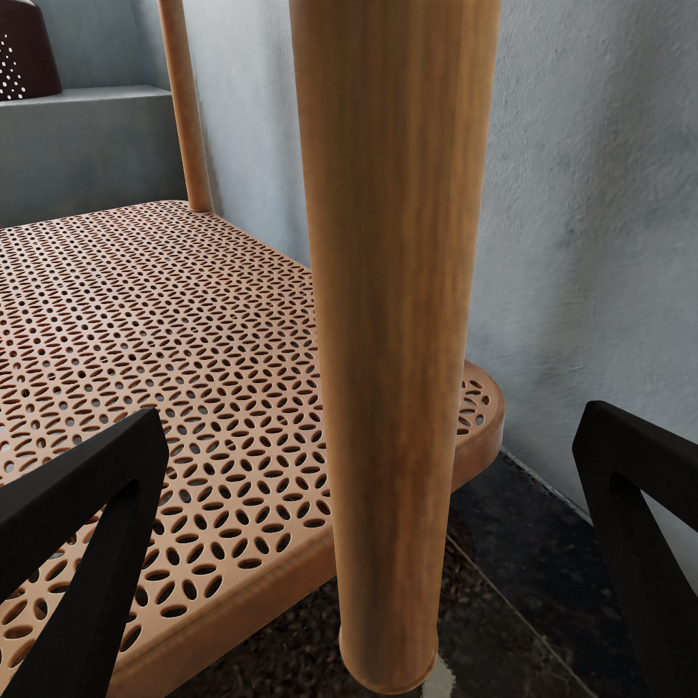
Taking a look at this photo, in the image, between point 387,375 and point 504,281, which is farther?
point 504,281

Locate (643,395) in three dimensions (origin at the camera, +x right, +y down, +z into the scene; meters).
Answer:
(0.241, 0.038, 0.392)

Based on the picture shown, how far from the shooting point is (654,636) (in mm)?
79

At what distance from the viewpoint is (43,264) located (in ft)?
2.234

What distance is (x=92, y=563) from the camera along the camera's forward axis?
8.6cm

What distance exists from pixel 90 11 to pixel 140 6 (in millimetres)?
163

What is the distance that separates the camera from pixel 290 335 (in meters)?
0.516

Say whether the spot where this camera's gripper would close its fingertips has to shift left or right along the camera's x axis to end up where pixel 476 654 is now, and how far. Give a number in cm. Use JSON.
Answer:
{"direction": "right", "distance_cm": 9.4}

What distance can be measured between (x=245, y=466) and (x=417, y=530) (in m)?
0.421

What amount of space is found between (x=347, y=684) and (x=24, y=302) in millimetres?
549

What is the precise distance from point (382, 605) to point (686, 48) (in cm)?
36.7

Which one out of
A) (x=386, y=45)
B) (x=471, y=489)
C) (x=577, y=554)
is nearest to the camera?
(x=386, y=45)

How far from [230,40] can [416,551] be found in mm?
996

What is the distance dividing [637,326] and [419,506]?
32.6 cm

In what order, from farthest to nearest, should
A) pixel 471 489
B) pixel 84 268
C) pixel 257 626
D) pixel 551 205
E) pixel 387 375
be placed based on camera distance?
pixel 84 268 → pixel 471 489 → pixel 551 205 → pixel 257 626 → pixel 387 375

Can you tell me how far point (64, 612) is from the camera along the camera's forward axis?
0.081m

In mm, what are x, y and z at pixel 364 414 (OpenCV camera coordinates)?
(4, 16, 118)

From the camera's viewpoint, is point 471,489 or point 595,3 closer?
point 595,3

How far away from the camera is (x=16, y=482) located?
0.068 m

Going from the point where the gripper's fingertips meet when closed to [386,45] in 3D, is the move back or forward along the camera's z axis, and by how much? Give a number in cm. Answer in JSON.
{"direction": "back", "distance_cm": 2.8}

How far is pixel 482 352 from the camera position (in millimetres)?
544

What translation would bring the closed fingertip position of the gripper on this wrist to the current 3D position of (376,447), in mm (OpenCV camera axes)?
(3, 8, 20)

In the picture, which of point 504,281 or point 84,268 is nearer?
point 504,281

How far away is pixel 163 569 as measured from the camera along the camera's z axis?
0.949ft

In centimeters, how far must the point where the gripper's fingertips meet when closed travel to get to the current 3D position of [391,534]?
5.4

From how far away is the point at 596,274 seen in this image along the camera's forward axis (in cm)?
39.7

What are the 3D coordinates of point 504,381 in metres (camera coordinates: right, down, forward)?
(0.171, 0.036, 0.526)
